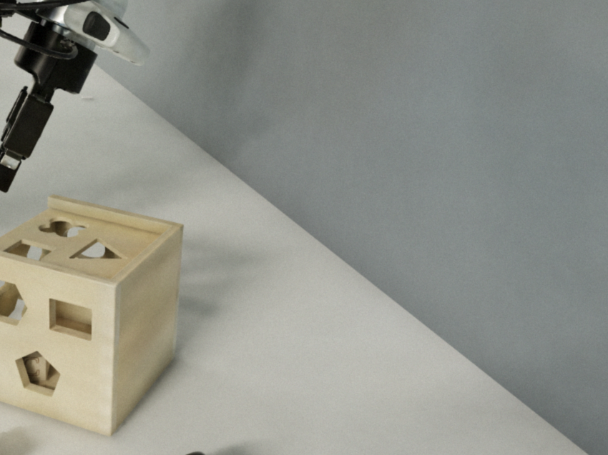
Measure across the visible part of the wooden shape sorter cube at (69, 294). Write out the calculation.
True size ≈ 19.9 cm
Edge pixels: (42, 414), (91, 202)
Size in pixels = √((91 − 42)² + (414 − 202)²) = 218 px
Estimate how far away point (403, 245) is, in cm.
88.7
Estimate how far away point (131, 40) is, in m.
0.77
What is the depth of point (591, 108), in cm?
64.1
